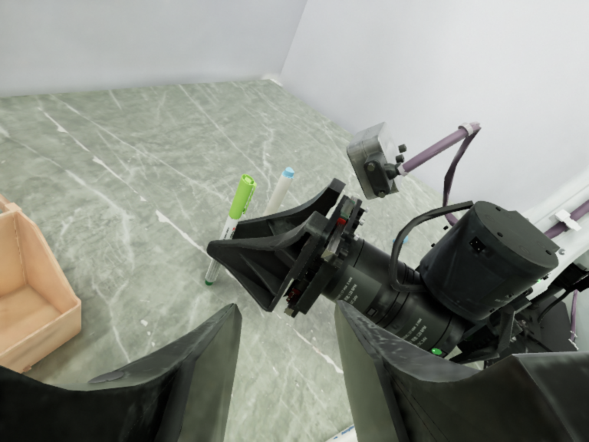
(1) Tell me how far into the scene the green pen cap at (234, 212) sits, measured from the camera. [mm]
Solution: The green pen cap at (234, 212) sits about 271 mm away.
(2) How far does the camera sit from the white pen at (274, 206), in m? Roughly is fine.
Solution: 0.35 m.
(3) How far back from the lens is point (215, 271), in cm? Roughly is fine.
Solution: Somewhere near 32 cm.
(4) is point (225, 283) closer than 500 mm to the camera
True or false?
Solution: True
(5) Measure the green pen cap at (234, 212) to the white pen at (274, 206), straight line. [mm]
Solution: Just about 88 mm.
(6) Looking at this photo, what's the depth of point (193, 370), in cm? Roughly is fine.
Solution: 8 cm.
